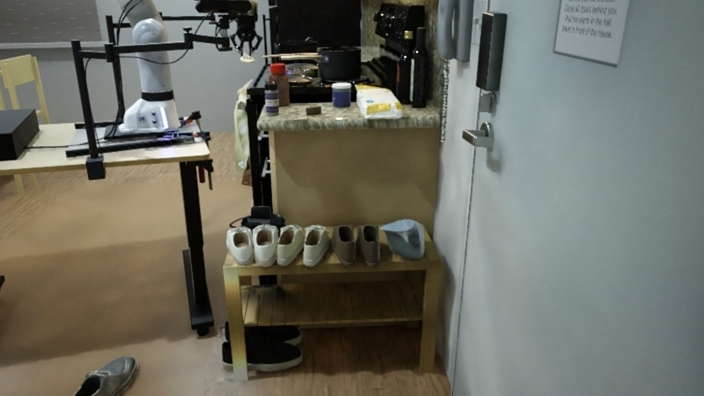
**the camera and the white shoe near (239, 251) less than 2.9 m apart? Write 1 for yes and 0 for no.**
1

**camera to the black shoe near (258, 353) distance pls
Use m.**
Close to 1.80 m.

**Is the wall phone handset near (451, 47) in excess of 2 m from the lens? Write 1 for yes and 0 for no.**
0

